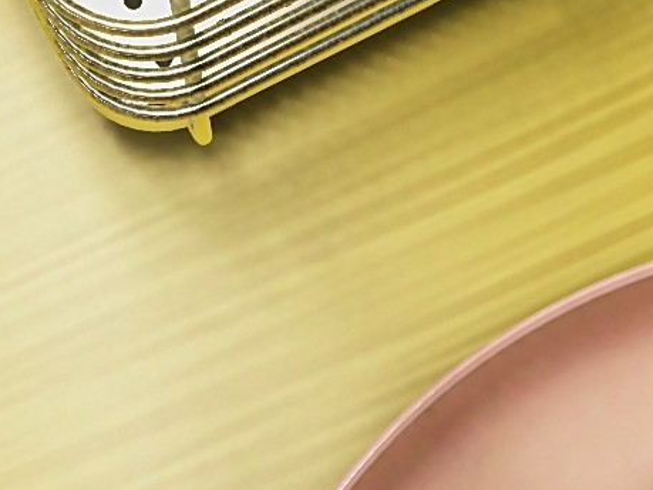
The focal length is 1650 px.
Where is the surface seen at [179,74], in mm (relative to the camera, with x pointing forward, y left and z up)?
(235, 21, 24)

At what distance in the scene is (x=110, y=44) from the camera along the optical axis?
8.84 inches

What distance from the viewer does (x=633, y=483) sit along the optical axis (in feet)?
0.891

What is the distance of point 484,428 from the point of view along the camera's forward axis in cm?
26.4

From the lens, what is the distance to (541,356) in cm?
26.0

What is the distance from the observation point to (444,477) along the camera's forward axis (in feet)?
0.867

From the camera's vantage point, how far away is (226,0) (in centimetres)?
21.5

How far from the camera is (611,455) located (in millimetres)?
271

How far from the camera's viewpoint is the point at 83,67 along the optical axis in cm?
24.5

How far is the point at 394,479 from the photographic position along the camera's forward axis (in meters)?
0.257
